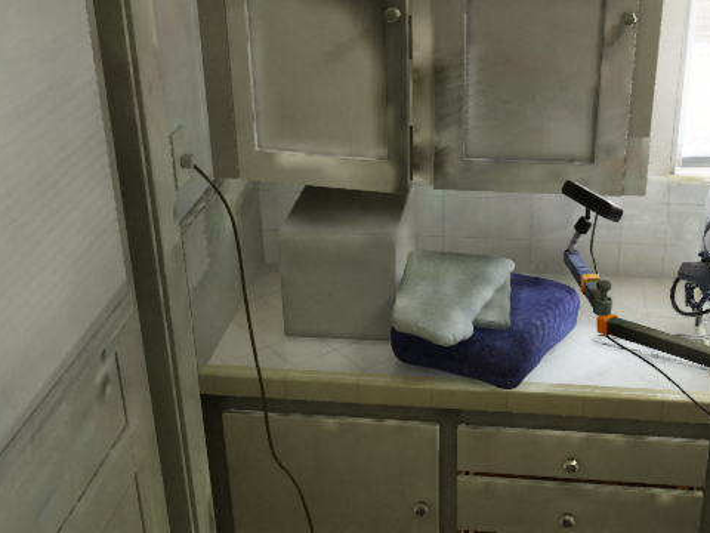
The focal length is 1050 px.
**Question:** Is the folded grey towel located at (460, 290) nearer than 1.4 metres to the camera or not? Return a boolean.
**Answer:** false

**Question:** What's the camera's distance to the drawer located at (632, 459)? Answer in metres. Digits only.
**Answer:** 2.2

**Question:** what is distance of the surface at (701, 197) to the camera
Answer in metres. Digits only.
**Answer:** 2.5

